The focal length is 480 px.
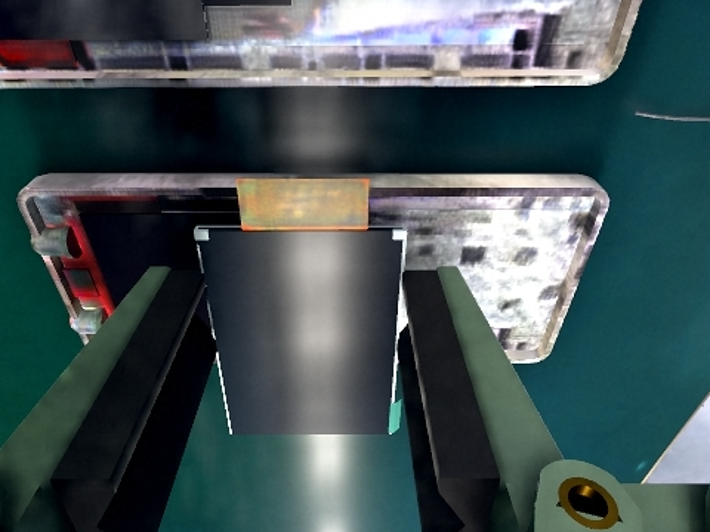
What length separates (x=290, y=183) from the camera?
0.091 metres

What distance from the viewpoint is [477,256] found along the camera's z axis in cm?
12.0

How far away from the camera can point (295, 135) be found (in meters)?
0.107

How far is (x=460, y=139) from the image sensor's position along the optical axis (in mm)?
109

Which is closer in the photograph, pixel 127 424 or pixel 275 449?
pixel 127 424

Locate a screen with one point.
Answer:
[281, 328]

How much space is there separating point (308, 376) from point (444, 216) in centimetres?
5.0

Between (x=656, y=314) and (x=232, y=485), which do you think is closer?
(x=656, y=314)

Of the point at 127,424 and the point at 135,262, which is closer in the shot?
the point at 127,424

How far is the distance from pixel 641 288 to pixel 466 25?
9.4 cm

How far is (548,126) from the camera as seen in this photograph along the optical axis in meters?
0.108

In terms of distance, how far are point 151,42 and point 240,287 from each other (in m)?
0.050

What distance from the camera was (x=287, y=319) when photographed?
0.350ft

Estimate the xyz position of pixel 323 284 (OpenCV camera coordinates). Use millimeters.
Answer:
(-7, 4, 102)

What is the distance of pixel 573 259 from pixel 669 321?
0.166 feet

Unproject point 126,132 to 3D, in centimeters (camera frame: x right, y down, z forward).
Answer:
(-5.1, -3.0, 10.6)

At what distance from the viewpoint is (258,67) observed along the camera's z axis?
91mm

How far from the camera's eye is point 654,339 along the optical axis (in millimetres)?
151
